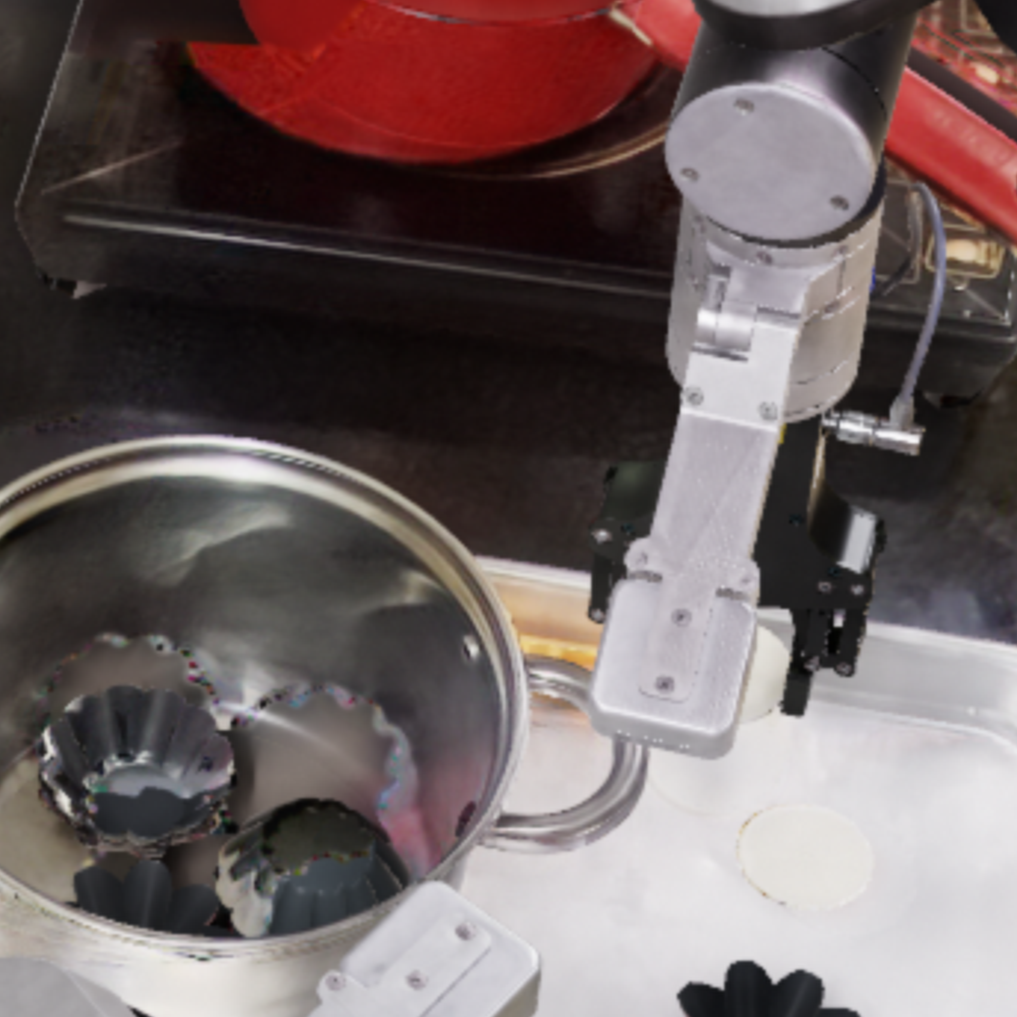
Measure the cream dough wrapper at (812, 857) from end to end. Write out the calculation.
Real size: about 4.6 cm
Edges: (736, 857), (871, 857)
Size in pixels = 871 - 736 = 135 px
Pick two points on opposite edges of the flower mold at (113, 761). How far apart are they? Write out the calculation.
Real size: about 6.2 cm
Edges: (47, 753), (230, 777)
Size in pixels = sqrt((230 - 47)^2 + (777 - 753)^2) = 185 px
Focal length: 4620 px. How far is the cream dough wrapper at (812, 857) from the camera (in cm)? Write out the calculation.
Distance = focal length * real size / size in pixels = 4620 * 4.6 / 135 = 157.4 cm
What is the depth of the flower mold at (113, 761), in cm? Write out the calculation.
Distance = focal length * real size / size in pixels = 4620 * 6.2 / 185 = 154.8 cm
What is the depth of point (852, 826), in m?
1.566
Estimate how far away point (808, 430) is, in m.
1.374
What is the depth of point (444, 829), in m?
1.532
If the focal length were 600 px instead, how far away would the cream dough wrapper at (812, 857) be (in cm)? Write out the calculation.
Distance = focal length * real size / size in pixels = 600 * 4.6 / 135 = 20.4 cm
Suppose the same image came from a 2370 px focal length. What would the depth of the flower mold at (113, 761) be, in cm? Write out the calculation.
Distance = focal length * real size / size in pixels = 2370 * 6.2 / 185 = 79.4 cm
